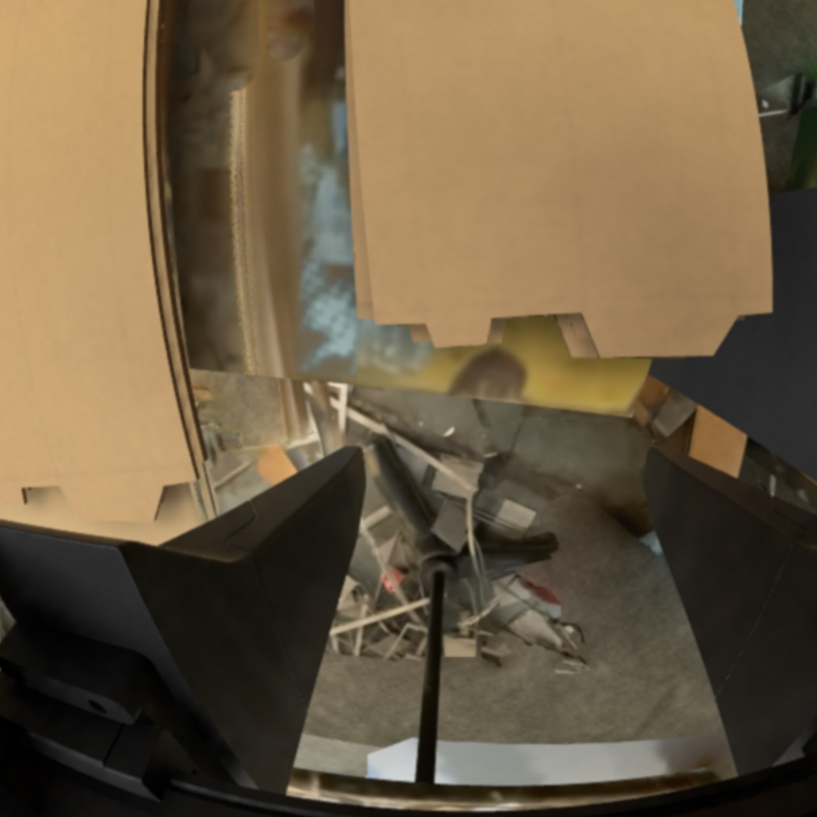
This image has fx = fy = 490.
Prompt: left or right to line up w/ pixel (635, 269)?
Response: right

Prompt: Along the gripper's pointing direction, would pixel (287, 321) lie beyond a 100 millimetres advance? Write 1 for yes and 0 for no.
Response: 0

Prompt: camera image wise should i go up or down to be aiming at pixel (287, 321)
Response: Up in the wrist-cam view.

Prompt: Tell me how to nudge the arm so it's aiming right at pixel (580, 50).
Response: Move 22 millimetres to the right and 106 millimetres up.

Prompt: Which way, and how far, should the hand shift sideways to be centered on pixel (287, 321)?
Response: Approximately 70 millimetres to the left.

Prompt: My hand camera: how far up or down to pixel (635, 269) from my aim?
Response: Target offset 42 millimetres up.

Prompt: Determine if the end effector, advanced 60 millimetres along its pointing direction, would still be short of pixel (635, 269). Write 1 for yes and 0 for no.
Response: 0

